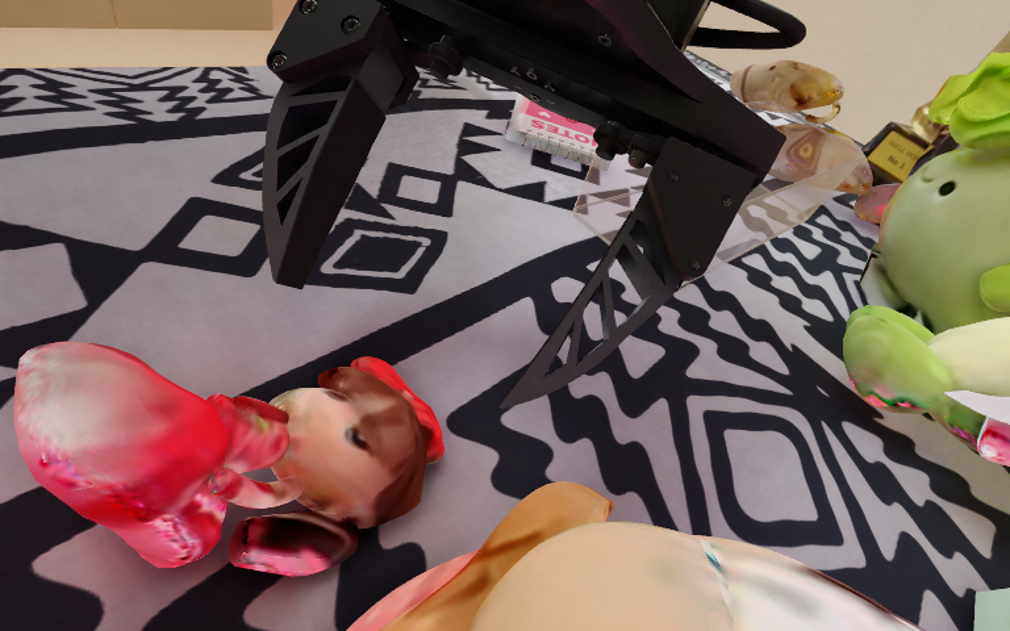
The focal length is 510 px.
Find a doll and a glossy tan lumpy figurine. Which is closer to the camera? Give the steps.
Doll: pixel (345, 469), depth ≈ 14.8 cm
Glossy tan lumpy figurine: pixel (793, 79), depth ≈ 44.9 cm
Compare the depths: 14.8 < 44.9
Closer: doll
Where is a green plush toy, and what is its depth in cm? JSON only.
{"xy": [881, 371], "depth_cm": 25.5}
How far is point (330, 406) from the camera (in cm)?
15.7
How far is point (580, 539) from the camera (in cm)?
7.7
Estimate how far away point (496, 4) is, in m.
0.148
